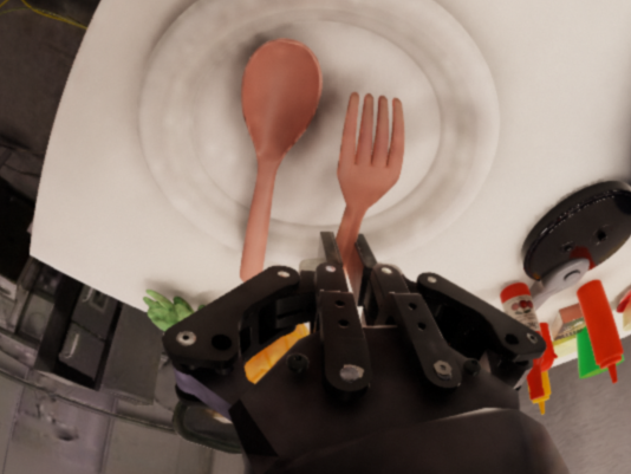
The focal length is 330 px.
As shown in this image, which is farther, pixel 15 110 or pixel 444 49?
pixel 15 110

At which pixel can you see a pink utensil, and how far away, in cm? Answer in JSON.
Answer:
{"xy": [359, 190], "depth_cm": 13.2}

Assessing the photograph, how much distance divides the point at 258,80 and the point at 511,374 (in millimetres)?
147

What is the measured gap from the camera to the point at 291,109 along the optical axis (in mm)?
138

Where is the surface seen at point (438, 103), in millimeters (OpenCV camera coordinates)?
(59, -62, 140)

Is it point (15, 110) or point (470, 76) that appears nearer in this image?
point (470, 76)

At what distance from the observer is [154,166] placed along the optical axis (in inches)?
5.84

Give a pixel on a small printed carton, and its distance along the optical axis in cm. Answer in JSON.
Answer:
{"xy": [566, 323], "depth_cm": 31.9}

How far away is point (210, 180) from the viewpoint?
0.590 ft

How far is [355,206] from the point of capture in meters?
0.139

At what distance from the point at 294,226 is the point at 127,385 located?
1419 mm

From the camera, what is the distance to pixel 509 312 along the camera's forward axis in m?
0.264

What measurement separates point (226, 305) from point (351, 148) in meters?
0.071

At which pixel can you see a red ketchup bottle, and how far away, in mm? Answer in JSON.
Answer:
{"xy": [594, 325], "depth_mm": 255}

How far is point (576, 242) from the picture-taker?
199 millimetres

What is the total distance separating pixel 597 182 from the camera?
0.172 metres

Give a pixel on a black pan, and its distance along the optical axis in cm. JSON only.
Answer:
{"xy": [599, 229], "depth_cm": 18.7}

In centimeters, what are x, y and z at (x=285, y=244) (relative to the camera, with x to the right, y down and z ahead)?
(-1.9, 0.5, 21.0)

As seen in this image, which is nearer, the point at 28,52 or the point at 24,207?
the point at 28,52

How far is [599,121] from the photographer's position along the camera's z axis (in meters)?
0.135

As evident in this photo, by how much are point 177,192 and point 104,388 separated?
55.22 inches
